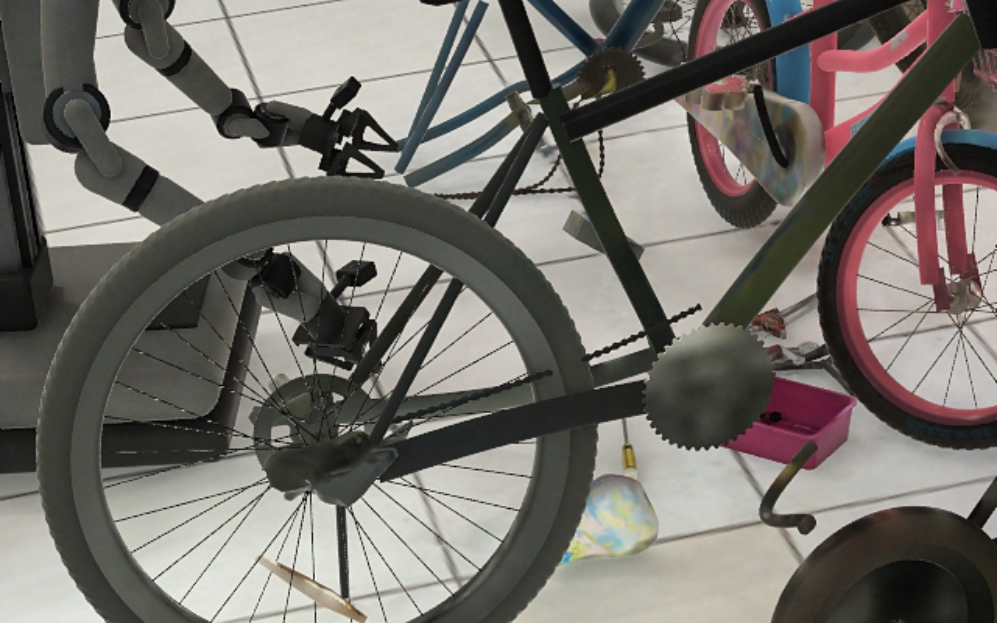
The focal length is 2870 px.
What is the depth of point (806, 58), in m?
4.489
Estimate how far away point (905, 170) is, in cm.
403.4
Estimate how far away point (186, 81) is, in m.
4.409
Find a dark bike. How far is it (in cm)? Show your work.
Position in the image: (852, 172)
Edges: (826, 166), (856, 192)
Span in the image = sqrt((856 - 826)^2 + (192 - 166)^2) = 40 px
True span: about 4.9 cm
Distance = focal length * true span / span in the image = 2870 * 4.9 / 40 = 351.6 cm
